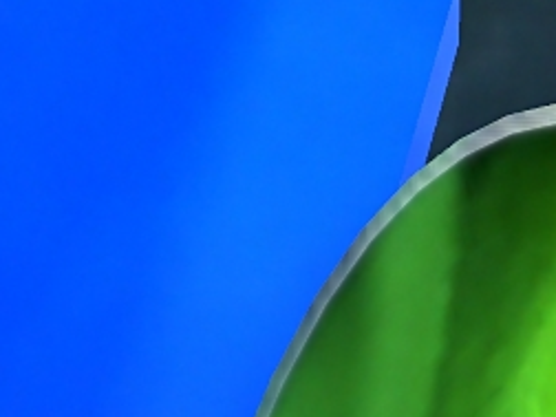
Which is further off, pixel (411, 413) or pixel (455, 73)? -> pixel (455, 73)
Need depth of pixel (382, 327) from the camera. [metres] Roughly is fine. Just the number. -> 0.30
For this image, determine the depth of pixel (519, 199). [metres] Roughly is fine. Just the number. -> 0.32
